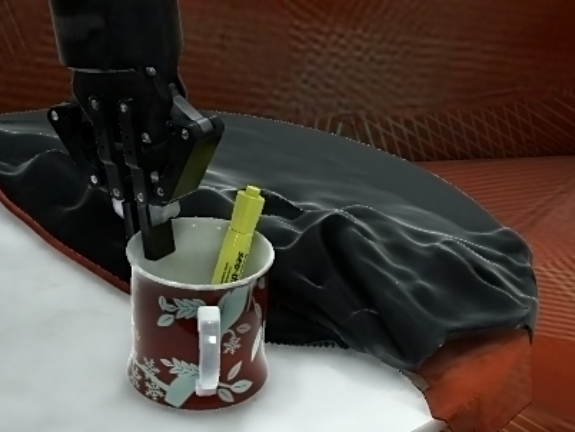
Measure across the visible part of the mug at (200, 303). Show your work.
Real span ≈ 12.9 cm
Opposite edges: (200, 217), (200, 410)
Span in the image = 410 - 217 = 193 px
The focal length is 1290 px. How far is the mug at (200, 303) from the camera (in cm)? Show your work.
Depth = focal length × real span / span in the image = 1290 × 12.9 / 193 = 86.2 cm
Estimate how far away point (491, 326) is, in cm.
89.6
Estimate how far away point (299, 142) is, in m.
1.21
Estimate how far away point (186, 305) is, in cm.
77.8
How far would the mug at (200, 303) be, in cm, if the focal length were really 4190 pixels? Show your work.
Depth = focal length × real span / span in the image = 4190 × 12.9 / 193 = 280.1 cm
